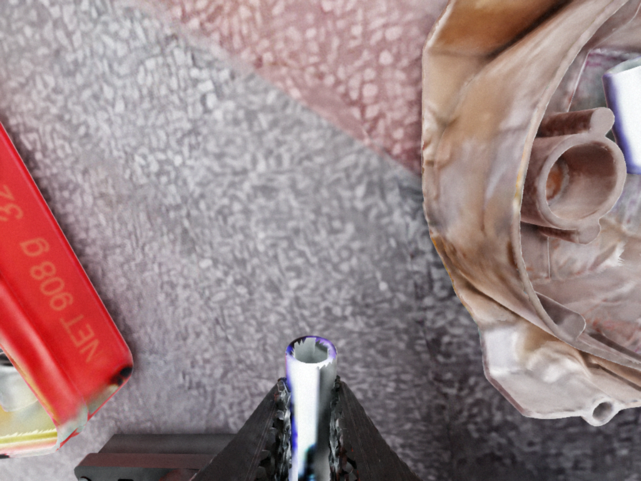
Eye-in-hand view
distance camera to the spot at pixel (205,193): 18 centimeters
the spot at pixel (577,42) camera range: 8 centimeters
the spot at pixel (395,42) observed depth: 14 centimeters
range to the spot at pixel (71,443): 27 centimeters
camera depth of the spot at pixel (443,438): 20 centimeters
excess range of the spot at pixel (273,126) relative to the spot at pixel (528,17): 6 centimeters
